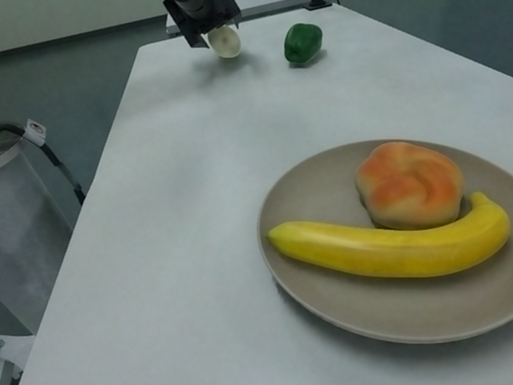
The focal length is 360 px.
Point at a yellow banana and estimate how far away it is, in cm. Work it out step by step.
Position in the image: (318, 242)
Edges: (297, 259), (510, 225)
Span in pixels = sqrt((510 - 297)**2 + (259 - 225)**2) = 216 px
Physical span ~ 15.6 cm
Depth = focal length * physical span / span in pixels = 360 * 15.6 / 216 = 26.0 cm
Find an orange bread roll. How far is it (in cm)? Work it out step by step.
Position in the image: (390, 184)
Edges: (354, 174), (460, 200)
Span in pixels = sqrt((460 - 354)**2 + (200 - 174)**2) = 109 px
Physical span ~ 9.0 cm
Depth = focal length * physical span / span in pixels = 360 * 9.0 / 109 = 29.7 cm
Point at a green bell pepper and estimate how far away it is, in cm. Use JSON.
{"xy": [301, 52], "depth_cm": 66.2}
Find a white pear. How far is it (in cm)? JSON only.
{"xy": [222, 37], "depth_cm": 76.0}
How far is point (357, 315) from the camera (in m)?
0.250
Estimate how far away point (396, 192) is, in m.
0.294
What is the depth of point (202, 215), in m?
0.379
